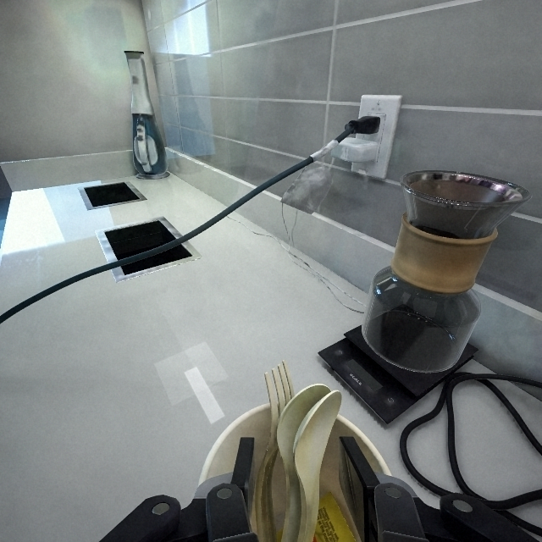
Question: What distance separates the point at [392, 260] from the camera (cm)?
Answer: 36 cm

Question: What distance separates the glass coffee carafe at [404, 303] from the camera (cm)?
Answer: 33 cm

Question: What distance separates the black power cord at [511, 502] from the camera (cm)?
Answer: 26 cm

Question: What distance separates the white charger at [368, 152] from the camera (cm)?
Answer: 44 cm

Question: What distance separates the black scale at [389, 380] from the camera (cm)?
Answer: 37 cm

